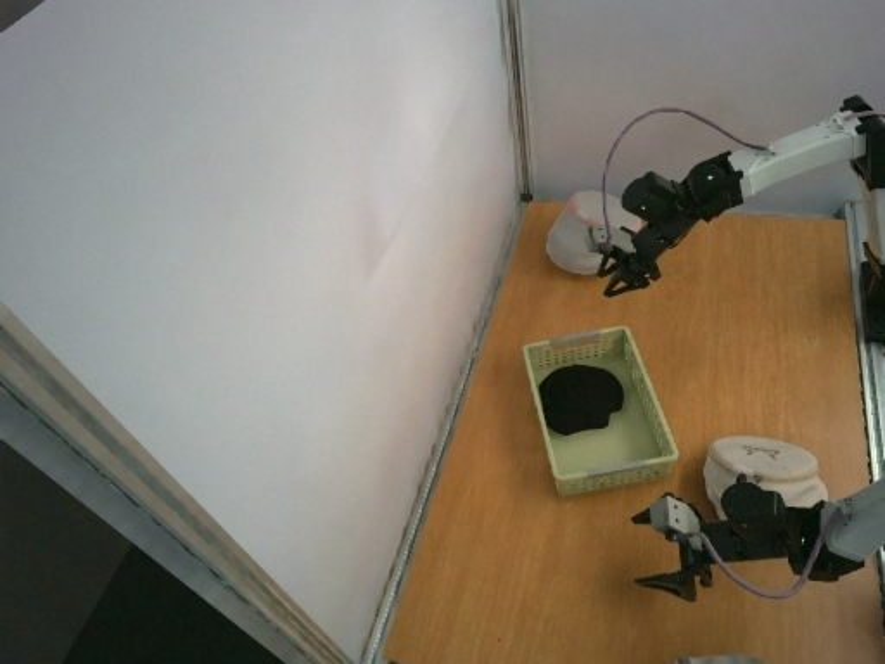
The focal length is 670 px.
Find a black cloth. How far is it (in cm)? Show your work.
Position in the image: (586, 388)
Endpoints: (542, 405), (623, 389)
Apparent size = √((623 − 542)² + (405 − 389)²) = 83 px
True size ≈ 15.5 cm
Depth = focal length × true size / apparent size = 670 × 15.5 / 83 = 125.1 cm
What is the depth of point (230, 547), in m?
0.61
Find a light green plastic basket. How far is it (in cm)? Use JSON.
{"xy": [611, 467], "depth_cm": 109.7}
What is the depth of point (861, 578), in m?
1.00
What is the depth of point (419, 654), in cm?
103.7
